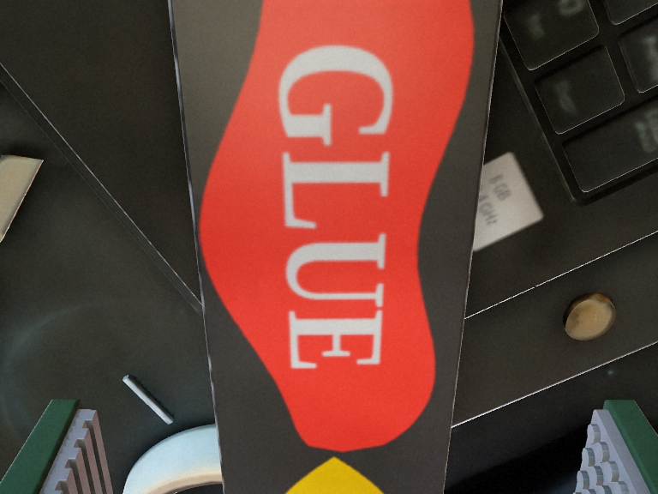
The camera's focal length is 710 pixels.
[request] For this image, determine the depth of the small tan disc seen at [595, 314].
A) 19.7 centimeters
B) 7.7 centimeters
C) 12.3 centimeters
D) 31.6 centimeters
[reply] A
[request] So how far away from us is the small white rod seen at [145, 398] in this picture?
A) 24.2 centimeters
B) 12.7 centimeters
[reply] A
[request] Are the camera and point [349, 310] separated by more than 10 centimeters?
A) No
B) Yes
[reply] B
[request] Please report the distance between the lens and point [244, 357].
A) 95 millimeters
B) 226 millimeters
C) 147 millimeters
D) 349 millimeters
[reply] C
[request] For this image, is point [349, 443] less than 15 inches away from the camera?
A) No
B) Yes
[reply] B
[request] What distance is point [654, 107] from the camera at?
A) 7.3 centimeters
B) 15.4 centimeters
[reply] B
